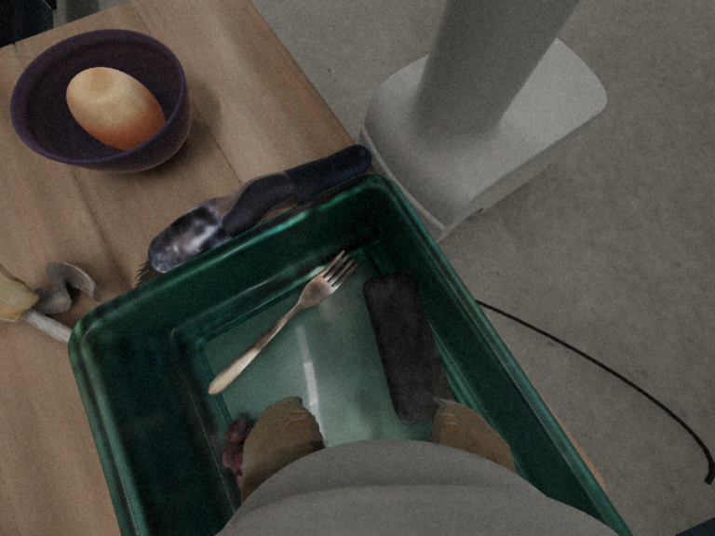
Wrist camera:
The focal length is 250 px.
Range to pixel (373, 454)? Looks like 61 millimetres.
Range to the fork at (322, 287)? Looks like 256 millimetres.
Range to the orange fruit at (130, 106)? Looks like 238 millimetres.
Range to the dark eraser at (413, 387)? Looks like 210 millimetres.
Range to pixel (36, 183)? Looks like 280 millimetres.
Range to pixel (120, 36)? Looks like 256 millimetres.
